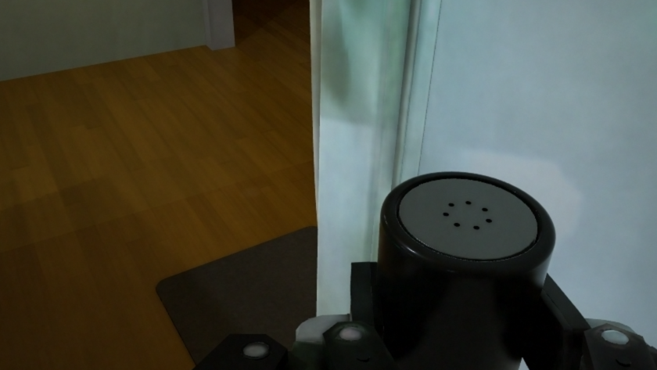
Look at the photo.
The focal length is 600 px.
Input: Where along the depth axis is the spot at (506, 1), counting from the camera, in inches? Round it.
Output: 10 inches
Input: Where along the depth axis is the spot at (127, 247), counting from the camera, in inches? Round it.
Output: 70 inches
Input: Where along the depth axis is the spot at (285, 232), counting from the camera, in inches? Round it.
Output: 72 inches
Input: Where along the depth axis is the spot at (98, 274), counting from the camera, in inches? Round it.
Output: 66 inches
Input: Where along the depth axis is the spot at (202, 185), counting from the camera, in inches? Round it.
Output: 80 inches
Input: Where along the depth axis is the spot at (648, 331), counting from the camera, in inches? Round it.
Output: 9 inches
